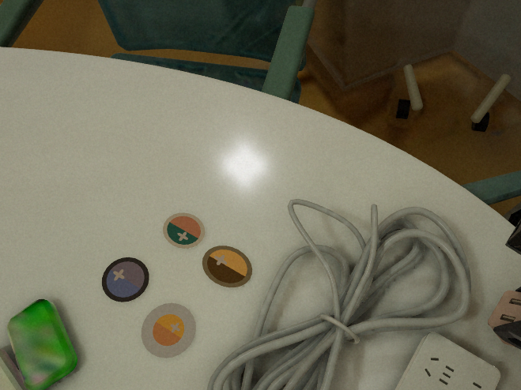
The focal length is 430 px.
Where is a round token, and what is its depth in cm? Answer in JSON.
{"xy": [225, 271], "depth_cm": 45.7}
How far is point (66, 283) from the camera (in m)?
0.463
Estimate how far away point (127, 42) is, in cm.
102.3
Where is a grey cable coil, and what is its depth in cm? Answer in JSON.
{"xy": [371, 259], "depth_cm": 39.5}
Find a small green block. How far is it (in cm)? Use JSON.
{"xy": [42, 354], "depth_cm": 41.6}
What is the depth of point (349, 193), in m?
0.489
